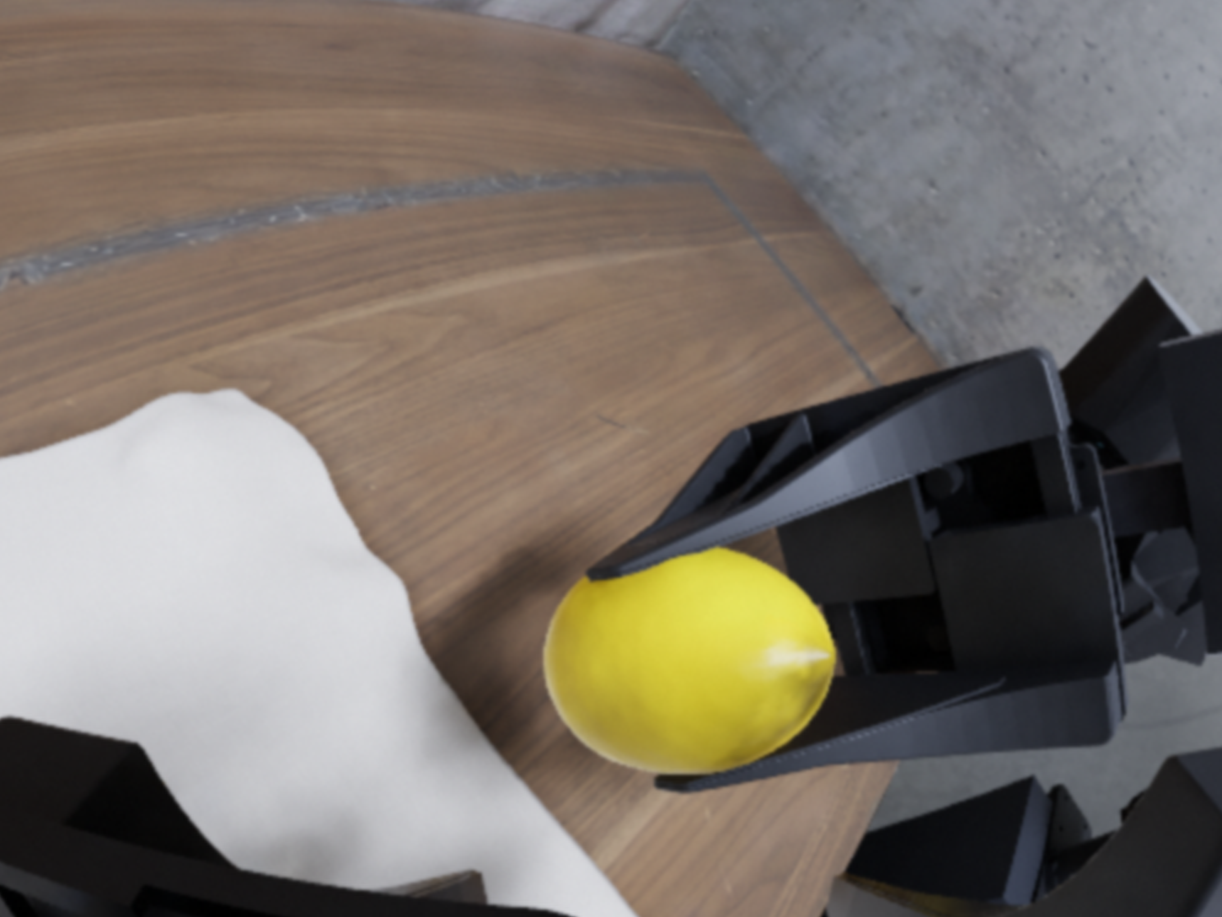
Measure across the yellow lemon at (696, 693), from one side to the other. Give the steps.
Actual span ≈ 5.0 cm
Edge pixels: (666, 560), (714, 771)
Span in pixels = √((714 - 666)² + (771 - 560)²) = 216 px
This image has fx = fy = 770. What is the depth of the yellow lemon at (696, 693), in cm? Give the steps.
Distance = focal length · actual span / span in pixels = 770 · 5.0 / 216 = 17.8 cm
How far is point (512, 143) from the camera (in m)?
0.548
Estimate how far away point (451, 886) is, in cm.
12.3
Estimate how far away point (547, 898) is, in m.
0.270
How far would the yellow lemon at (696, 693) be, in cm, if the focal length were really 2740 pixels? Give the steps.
Distance = focal length · actual span / span in pixels = 2740 · 5.0 / 216 = 63.4 cm
